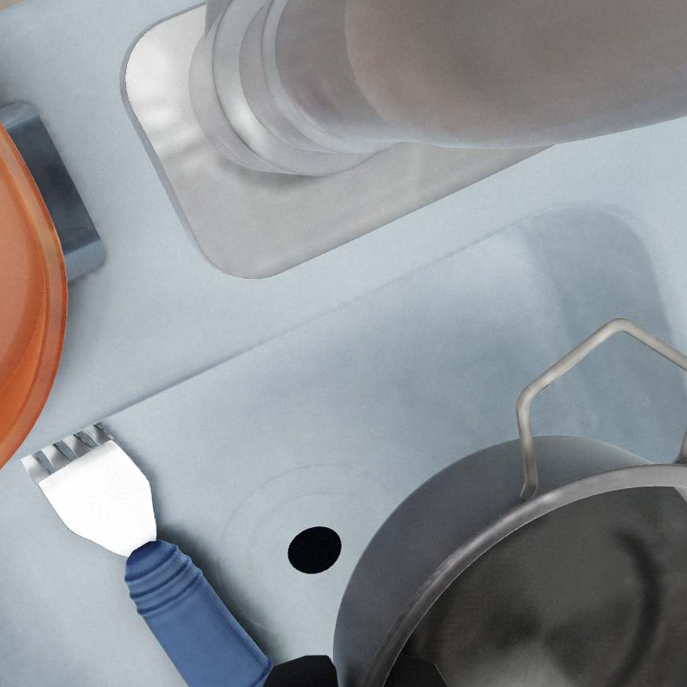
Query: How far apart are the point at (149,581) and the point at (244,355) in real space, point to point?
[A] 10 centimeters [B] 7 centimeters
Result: [B] 7 centimeters
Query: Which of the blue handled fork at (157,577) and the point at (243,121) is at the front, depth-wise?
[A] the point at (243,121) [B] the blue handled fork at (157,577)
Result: [A] the point at (243,121)
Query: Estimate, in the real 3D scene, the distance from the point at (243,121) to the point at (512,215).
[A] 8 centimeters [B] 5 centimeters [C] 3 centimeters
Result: [A] 8 centimeters
